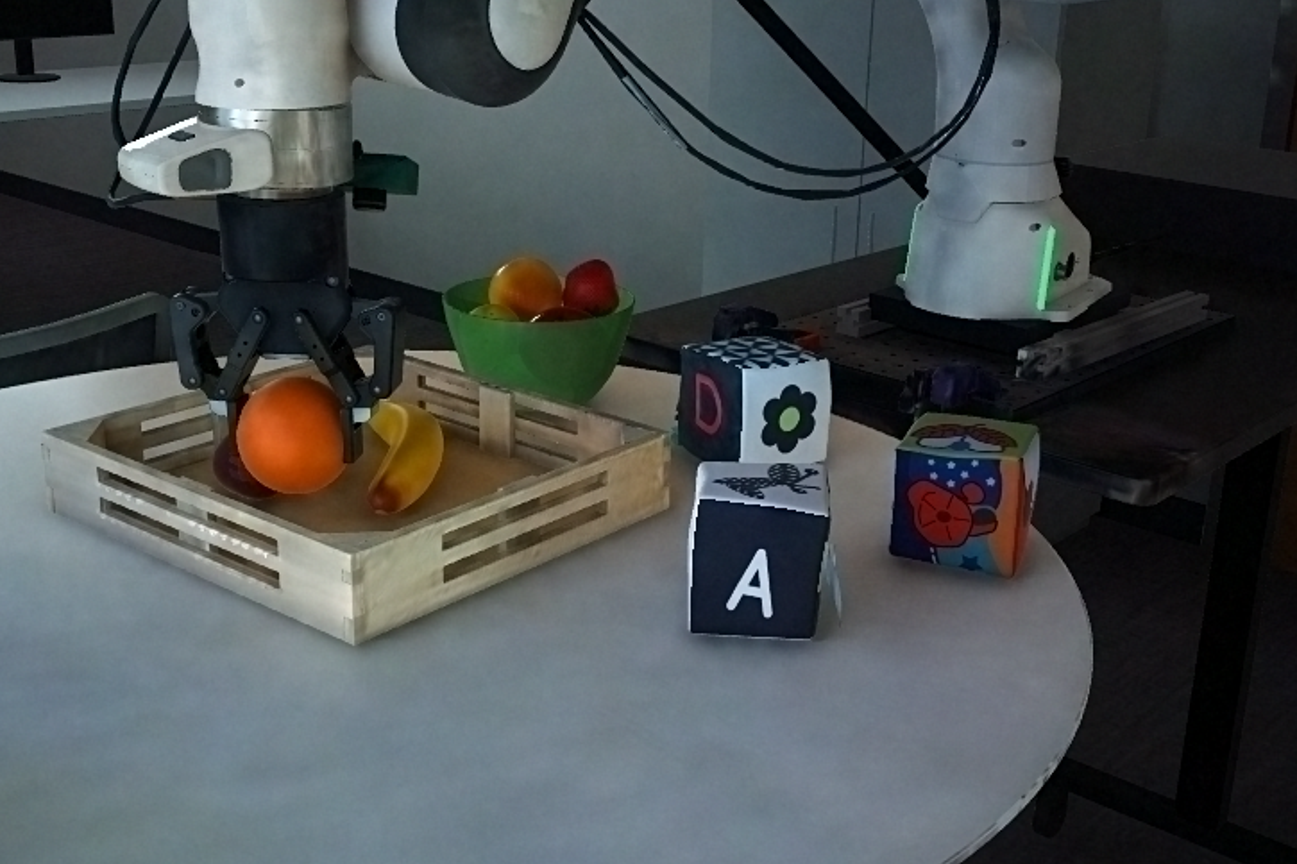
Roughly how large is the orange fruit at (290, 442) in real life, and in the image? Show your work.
True size ≈ 7.2 cm
Opposite edges: (287, 377), (294, 493)
Size in the image = √((294 - 287)² + (493 - 377)²) = 116 px
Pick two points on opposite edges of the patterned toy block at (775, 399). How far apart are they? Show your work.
True size ≈ 11.3 cm
Opposite edges: (678, 399), (831, 399)
Size in the image = 831 - 678 = 153 px
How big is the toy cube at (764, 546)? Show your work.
True size ≈ 10.7 cm
Opposite edges: (764, 463), (764, 638)
Size in the image = 638 - 463 = 175 px
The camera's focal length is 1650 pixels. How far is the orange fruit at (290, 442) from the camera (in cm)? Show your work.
Distance from the camera = focal length × true size / size in the image = 1650 × 7.2 / 116 = 102.4 cm
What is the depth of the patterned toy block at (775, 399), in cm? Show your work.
Distance from the camera = focal length × true size / size in the image = 1650 × 11.3 / 153 = 121.9 cm
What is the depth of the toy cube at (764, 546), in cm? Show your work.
Distance from the camera = focal length × true size / size in the image = 1650 × 10.7 / 175 = 100.9 cm
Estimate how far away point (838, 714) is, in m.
0.864
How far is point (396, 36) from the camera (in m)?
0.941
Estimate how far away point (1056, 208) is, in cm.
151.3
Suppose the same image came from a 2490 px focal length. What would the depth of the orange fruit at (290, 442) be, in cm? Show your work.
Distance from the camera = focal length × true size / size in the image = 2490 × 7.2 / 116 = 154.6 cm
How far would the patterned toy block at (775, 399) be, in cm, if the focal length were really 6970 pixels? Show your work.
Distance from the camera = focal length × true size / size in the image = 6970 × 11.3 / 153 = 514.8 cm
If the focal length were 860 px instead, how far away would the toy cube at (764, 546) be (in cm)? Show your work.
Distance from the camera = focal length × true size / size in the image = 860 × 10.7 / 175 = 52.6 cm
